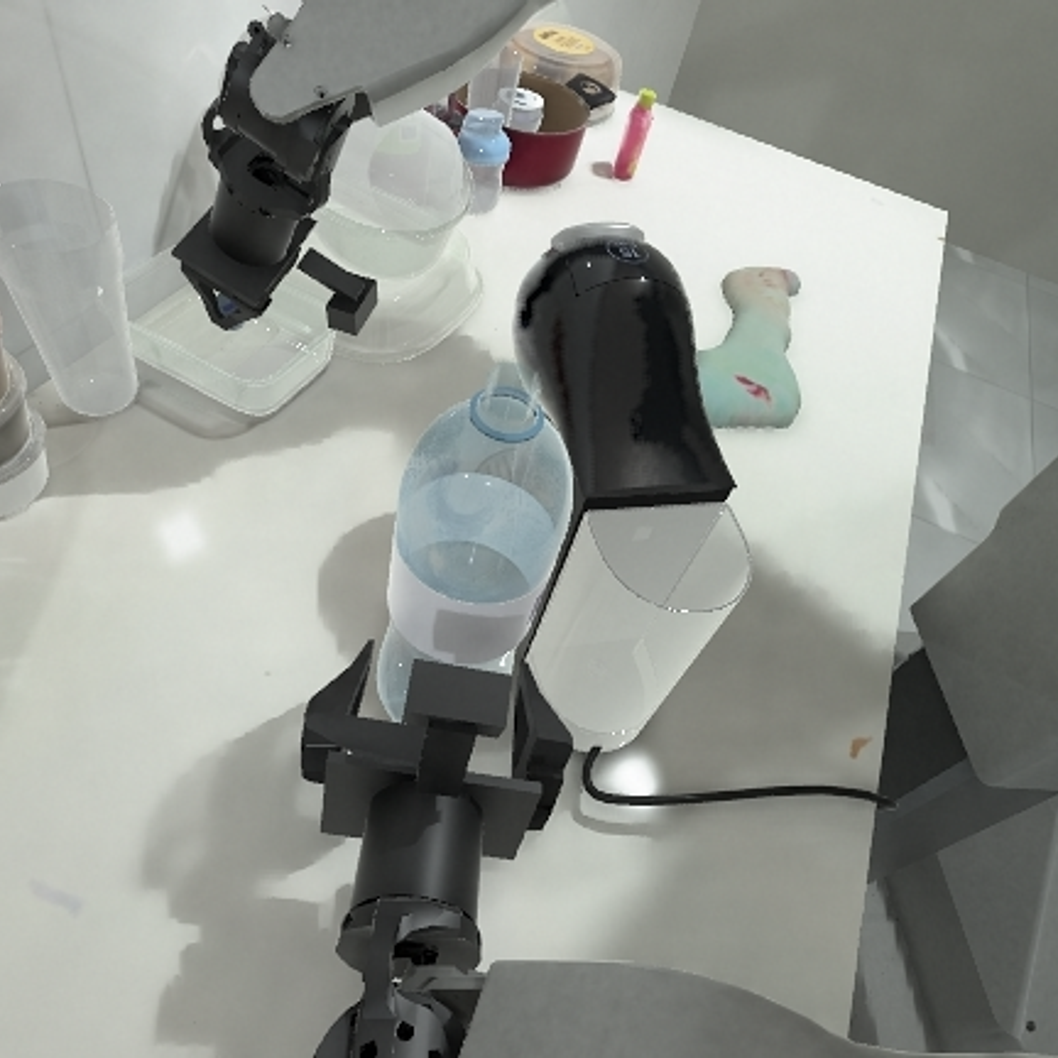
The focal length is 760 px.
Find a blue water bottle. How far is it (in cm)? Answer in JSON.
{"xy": [468, 581], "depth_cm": 35.2}
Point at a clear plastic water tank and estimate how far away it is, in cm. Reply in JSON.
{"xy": [660, 591], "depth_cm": 49.8}
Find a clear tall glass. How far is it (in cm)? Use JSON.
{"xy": [67, 226], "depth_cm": 56.9}
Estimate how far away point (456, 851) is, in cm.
34.0
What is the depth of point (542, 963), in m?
0.268
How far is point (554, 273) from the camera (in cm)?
44.0
